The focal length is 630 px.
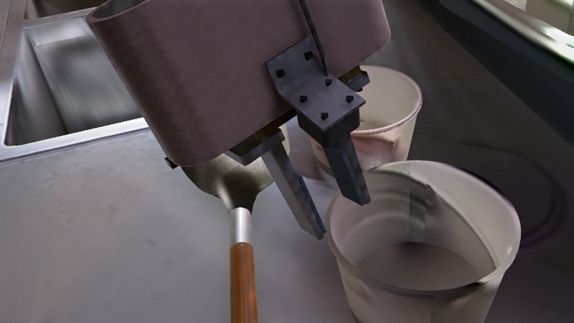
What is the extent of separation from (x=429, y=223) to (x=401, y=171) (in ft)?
0.17

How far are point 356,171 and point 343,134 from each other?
0.07 m

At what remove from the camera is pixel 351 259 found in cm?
49.0

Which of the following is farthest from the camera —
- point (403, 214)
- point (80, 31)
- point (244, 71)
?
point (80, 31)

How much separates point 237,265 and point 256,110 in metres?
0.21

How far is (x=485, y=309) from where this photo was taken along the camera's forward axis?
1.395 ft

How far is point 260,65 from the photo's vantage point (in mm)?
309

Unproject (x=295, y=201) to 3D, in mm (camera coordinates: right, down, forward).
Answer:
(5, 23, 362)

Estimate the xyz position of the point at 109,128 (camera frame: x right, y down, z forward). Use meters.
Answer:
(-0.196, -0.036, 0.696)

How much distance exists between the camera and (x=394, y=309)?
1.332 feet

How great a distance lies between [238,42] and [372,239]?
0.25m

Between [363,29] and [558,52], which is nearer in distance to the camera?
[363,29]

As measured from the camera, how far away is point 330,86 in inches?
12.33

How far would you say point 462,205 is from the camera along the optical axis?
0.48m

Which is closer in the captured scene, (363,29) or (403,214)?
(363,29)

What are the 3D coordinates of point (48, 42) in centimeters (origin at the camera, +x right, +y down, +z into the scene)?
(-35.7, -17.8, 94.3)

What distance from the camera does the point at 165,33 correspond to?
0.919ft

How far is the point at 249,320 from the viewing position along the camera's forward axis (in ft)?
1.48

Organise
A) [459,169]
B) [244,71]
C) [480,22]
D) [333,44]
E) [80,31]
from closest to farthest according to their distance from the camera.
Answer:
[244,71]
[333,44]
[459,169]
[480,22]
[80,31]

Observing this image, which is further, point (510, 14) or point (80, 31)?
point (80, 31)

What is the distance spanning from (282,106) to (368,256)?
223mm

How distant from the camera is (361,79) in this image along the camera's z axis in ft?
1.14

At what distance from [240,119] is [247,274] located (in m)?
0.20
